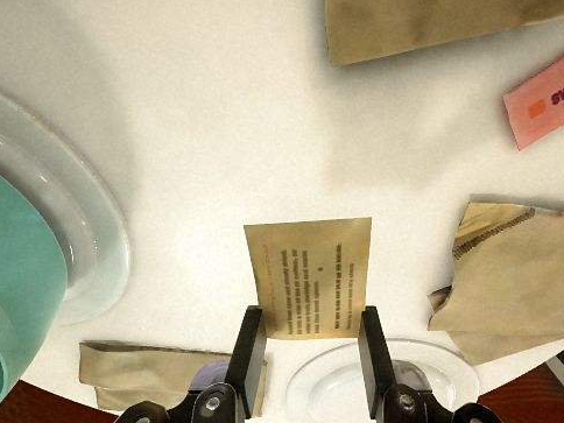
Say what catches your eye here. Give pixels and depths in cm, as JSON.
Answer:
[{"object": "pink packet", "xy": [550, 107], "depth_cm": 12.2}, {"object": "brown sugar packet", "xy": [310, 258], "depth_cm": 9.9}]

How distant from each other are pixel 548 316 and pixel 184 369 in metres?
0.295

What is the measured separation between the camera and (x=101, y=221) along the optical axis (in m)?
0.190

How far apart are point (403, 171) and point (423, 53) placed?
0.191ft

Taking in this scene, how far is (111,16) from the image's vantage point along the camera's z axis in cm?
14.1

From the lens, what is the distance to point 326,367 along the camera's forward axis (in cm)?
23.3

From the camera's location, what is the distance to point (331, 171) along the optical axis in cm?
15.8

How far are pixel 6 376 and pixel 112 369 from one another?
12.7 centimetres

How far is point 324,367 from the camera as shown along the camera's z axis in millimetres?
234

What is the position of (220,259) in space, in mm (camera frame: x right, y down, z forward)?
(-39, 35, 196)

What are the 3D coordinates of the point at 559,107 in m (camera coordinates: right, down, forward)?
(0.140, -0.051, 0.122)

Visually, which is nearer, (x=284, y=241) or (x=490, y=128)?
(x=284, y=241)

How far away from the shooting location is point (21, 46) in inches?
6.02

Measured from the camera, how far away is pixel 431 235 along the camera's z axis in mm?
167

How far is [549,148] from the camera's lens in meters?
0.134

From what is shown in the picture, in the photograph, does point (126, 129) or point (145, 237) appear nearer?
point (126, 129)

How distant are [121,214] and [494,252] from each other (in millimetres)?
240

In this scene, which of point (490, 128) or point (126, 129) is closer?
point (490, 128)
